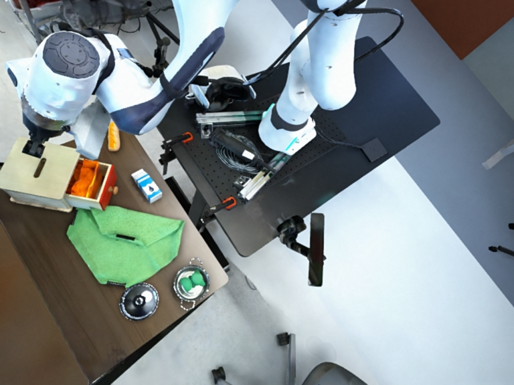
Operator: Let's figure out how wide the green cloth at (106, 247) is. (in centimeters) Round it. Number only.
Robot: 29
